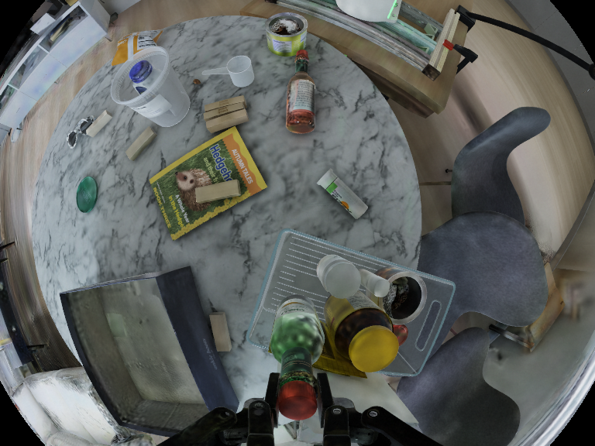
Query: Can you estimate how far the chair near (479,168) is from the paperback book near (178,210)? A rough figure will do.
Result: Approx. 97 cm.
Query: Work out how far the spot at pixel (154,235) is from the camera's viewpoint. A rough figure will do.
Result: Approx. 38 cm.
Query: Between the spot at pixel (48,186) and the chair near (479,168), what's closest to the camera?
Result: The spot at pixel (48,186).
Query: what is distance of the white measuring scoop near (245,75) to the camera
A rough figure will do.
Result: Approx. 36 cm.
